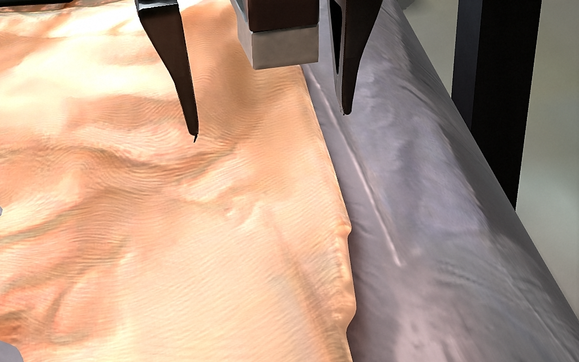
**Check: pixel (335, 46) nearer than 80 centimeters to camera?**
yes

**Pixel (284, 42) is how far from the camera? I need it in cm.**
50.0 centimeters

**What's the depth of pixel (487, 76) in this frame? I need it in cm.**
98.9 centimeters

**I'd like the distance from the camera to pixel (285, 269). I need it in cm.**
57.9 centimeters

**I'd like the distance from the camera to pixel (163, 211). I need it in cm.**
61.9 centimeters

